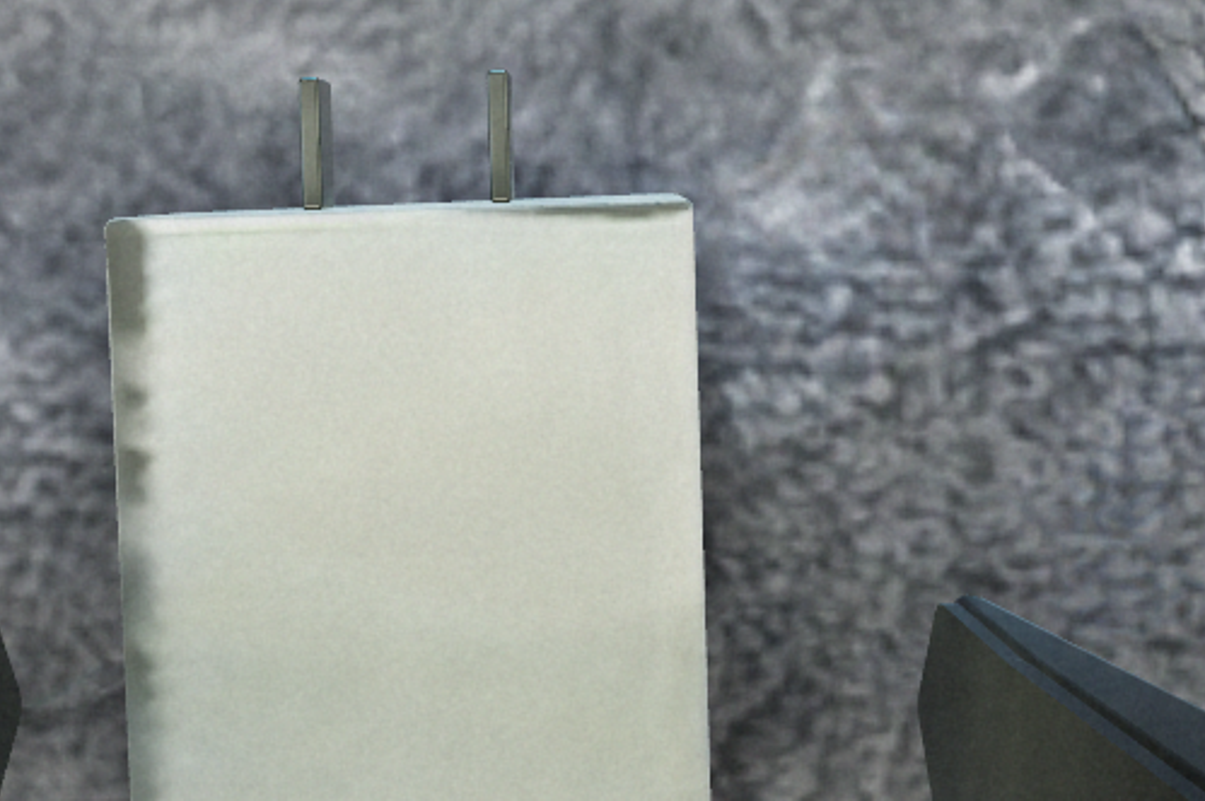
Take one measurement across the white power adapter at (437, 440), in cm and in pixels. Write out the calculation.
Actual size ~ 3.7 cm
Edges: (115, 450), (700, 432)
Size in pixels = sqrt((700 - 115)**2 + (450 - 432)**2) = 585 px
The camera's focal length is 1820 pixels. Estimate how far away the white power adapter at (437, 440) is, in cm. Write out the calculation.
Depth = focal length * actual size / size in pixels = 1820 * 3.7 / 585 = 11.5 cm
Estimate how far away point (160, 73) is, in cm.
14.1
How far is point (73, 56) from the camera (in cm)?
14.1
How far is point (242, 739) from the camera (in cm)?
11.4
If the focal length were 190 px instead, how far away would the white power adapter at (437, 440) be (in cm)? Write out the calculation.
Depth = focal length * actual size / size in pixels = 190 * 3.7 / 585 = 1.2 cm
